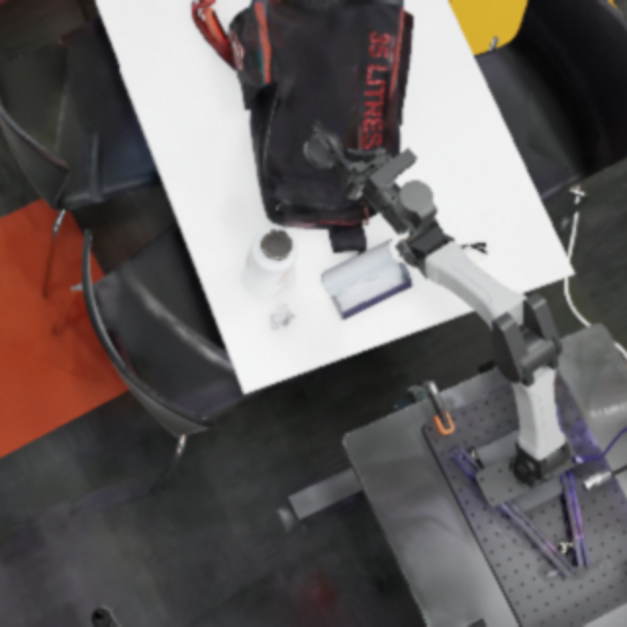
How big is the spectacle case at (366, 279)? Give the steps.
Real span ≈ 16.7 cm
Edge pixels: (331, 297), (400, 262)
Span in pixels = √((400 - 331)² + (297 - 262)²) = 77 px
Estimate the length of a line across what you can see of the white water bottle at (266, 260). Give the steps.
Real span ≈ 9.0 cm
Edge pixels: (249, 251), (289, 272)
Span in pixels = √((289 - 249)² + (272 - 251)²) = 45 px
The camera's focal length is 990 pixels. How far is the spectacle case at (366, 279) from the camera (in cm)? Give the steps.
Depth = focal length · real span / span in pixels = 990 · 16.7 / 77 = 214.7 cm
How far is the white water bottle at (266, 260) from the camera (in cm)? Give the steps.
Depth = focal length · real span / span in pixels = 990 · 9.0 / 45 = 198.0 cm
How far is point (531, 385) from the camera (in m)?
1.602
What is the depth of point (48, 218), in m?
2.810
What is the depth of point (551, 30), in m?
2.358
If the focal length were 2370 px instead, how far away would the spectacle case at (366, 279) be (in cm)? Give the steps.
Depth = focal length · real span / span in pixels = 2370 · 16.7 / 77 = 514.0 cm
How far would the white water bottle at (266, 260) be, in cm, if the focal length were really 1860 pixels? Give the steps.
Depth = focal length · real span / span in pixels = 1860 · 9.0 / 45 = 372.0 cm
